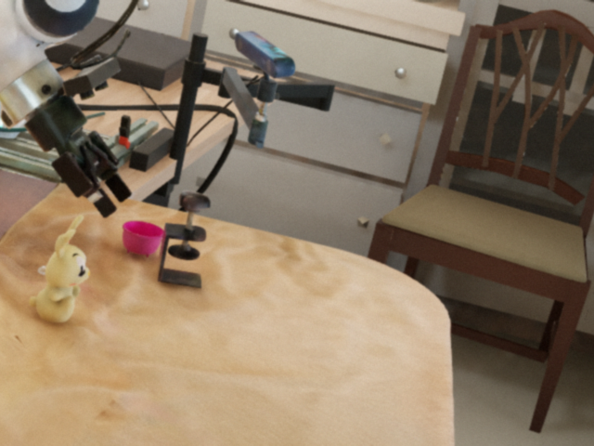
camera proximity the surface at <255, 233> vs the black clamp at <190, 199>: the black clamp at <190, 199>
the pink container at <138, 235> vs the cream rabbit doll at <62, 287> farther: the pink container
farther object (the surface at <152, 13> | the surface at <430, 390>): the surface at <152, 13>
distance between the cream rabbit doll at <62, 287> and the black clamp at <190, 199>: 0.26 m
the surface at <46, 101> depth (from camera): 2.01 m
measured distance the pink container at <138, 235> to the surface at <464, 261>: 1.59 m
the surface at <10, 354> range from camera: 1.71 m
